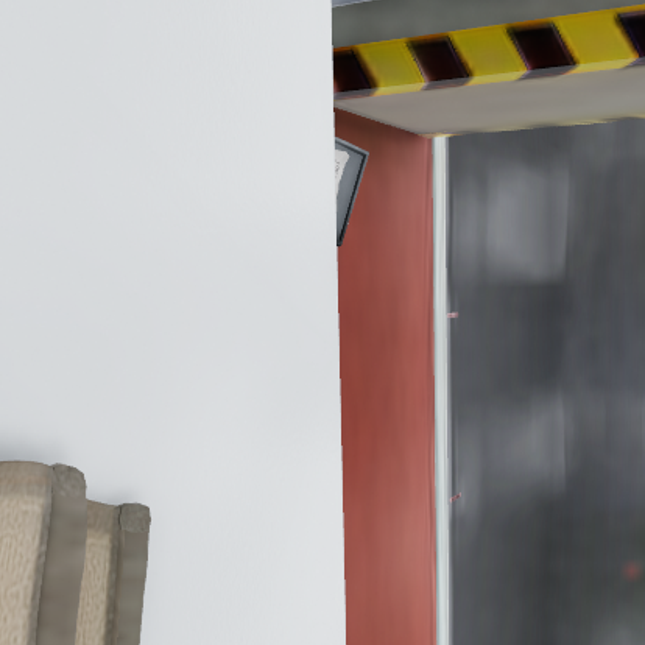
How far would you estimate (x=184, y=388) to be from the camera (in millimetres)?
389

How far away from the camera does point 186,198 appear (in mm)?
390

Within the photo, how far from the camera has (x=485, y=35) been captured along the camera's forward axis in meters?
2.044

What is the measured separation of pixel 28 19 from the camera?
1.036ft

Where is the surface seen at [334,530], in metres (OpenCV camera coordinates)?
(0.005, 0.094, 0.500)

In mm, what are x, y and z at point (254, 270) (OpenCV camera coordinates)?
(-27, -20, 434)

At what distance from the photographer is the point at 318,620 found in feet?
1.596

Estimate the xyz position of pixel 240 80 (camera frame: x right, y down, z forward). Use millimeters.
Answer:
(-32, -91, 424)

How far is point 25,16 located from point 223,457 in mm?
175

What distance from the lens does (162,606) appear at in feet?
1.236

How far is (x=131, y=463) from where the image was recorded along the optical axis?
36.0 centimetres

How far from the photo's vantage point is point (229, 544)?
0.417 m

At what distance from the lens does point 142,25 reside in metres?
0.366
